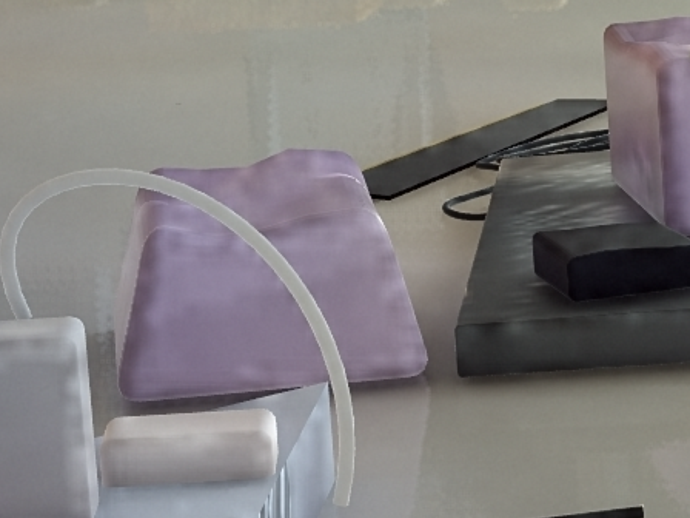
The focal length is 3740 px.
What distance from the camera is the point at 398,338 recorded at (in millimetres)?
1281

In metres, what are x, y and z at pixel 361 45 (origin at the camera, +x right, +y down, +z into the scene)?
(0.009, -0.115, 2.021)

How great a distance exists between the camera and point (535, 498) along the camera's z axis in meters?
1.135

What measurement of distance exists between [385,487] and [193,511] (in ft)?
0.453

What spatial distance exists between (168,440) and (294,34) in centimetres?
103.1

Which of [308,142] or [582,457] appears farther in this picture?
[308,142]

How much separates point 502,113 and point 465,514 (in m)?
0.679

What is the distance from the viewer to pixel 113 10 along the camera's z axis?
222.2 cm

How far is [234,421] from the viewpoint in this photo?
1071 millimetres

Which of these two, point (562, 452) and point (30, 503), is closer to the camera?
point (30, 503)

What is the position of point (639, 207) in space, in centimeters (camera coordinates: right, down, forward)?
(11.4, -2.0, 145.1)

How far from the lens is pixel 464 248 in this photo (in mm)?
1493

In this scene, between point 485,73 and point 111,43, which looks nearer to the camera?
point 485,73

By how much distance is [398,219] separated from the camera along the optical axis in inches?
61.36

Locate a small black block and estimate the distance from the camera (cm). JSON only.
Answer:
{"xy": [652, 248], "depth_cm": 130.1}

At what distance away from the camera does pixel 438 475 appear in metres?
1.168

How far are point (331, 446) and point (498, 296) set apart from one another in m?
0.169

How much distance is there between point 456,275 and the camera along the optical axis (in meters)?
1.447
